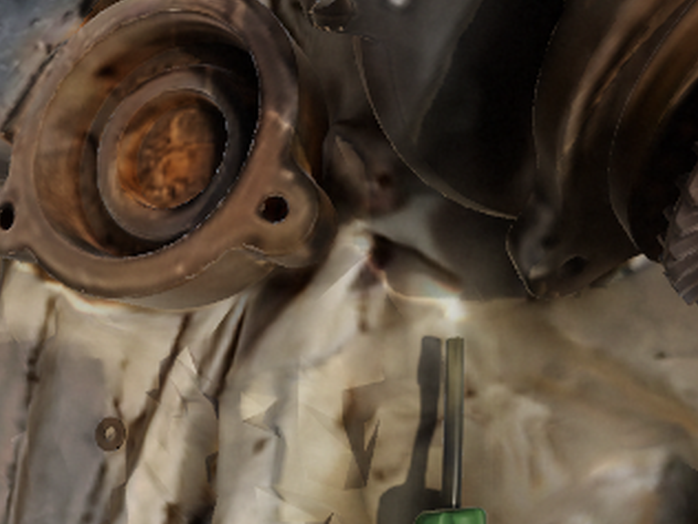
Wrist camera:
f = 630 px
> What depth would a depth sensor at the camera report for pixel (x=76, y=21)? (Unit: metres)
0.157 m.
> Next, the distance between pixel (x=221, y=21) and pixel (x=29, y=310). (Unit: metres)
0.097 m.
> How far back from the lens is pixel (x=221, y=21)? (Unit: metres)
0.143 m.
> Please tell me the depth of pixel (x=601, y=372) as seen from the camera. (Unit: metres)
0.129 m.
